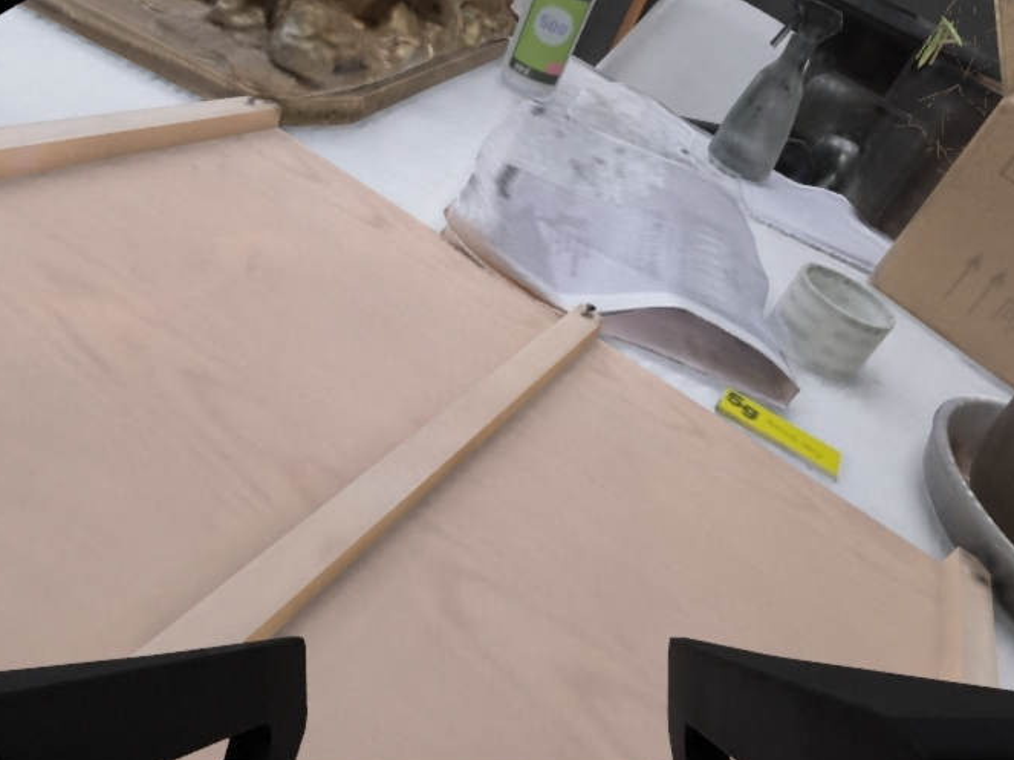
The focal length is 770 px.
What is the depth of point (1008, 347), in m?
0.75
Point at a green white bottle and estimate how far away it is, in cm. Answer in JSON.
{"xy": [548, 31], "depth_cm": 80.7}
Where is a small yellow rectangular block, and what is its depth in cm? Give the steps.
Position in the image: (782, 433)
Edge pixels: (720, 398), (839, 468)
Size in pixels = √((839 − 720)² + (468 − 398)²) = 138 px
Real size ≈ 8.8 cm
Distance from the camera = focal length × real size / size in pixels = 770 × 8.8 / 138 = 49.1 cm
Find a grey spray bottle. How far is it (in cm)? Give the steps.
Position in the image: (753, 121)
Edge pixels: (743, 92), (793, 121)
Size in pixels = √((793 − 743)² + (121 − 92)²) = 58 px
Real size ≈ 6.7 cm
Distance from the camera = focal length × real size / size in pixels = 770 × 6.7 / 58 = 88.9 cm
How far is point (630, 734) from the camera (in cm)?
29.2
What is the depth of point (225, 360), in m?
0.36
